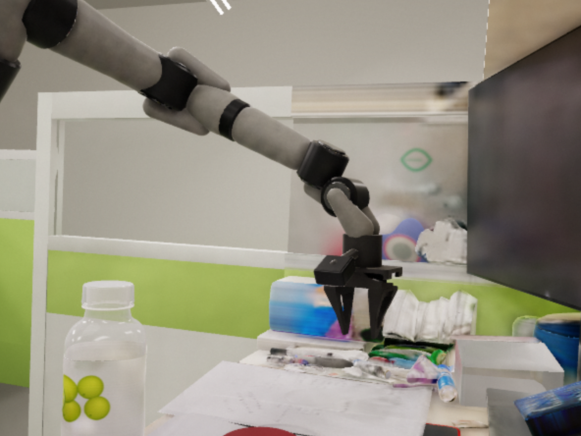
Depth check: which is nearer the camera, the light grey box at 504,361 or the lime drink bottle at 111,356?
Answer:
The lime drink bottle
Depth check: which is nearer the camera, the white paper sheets at 247,391 or the white tissues at 401,311?
Answer:
The white paper sheets
Depth check: which is nearer the camera, the surface at 566,207 or the surface at 105,32?
Answer:
The surface at 566,207
Depth check: which is nearer the camera, the surface at 422,311 or the surface at 75,37?
Answer:
The surface at 75,37
Depth check: which is nearer the camera, the surface at 116,37 or the surface at 480,231?
Answer:
The surface at 116,37
